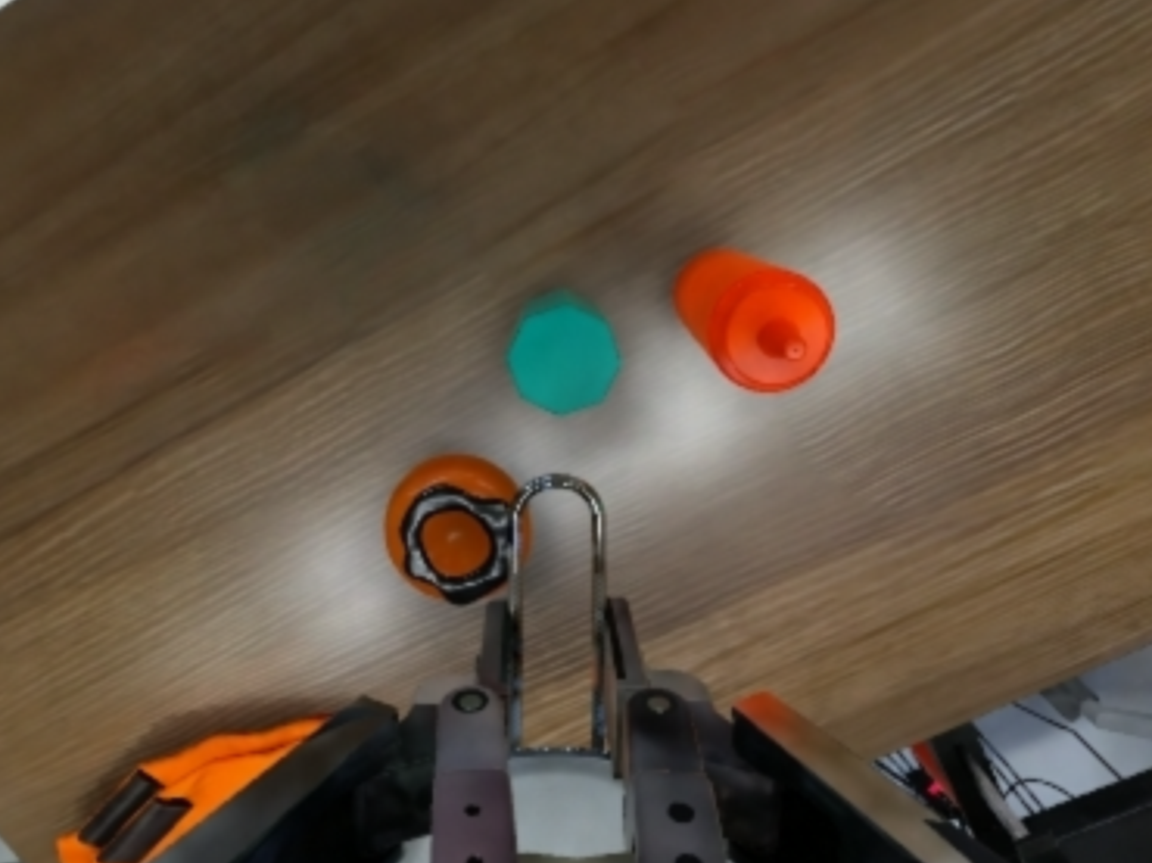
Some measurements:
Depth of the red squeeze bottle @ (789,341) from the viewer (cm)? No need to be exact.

Close to 18 centimetres.

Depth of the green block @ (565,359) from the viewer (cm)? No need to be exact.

Close to 26 centimetres.

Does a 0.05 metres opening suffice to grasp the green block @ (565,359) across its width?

Yes.

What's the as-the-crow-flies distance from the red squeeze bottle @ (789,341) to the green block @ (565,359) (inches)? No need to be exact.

Somewhere around 4 inches.

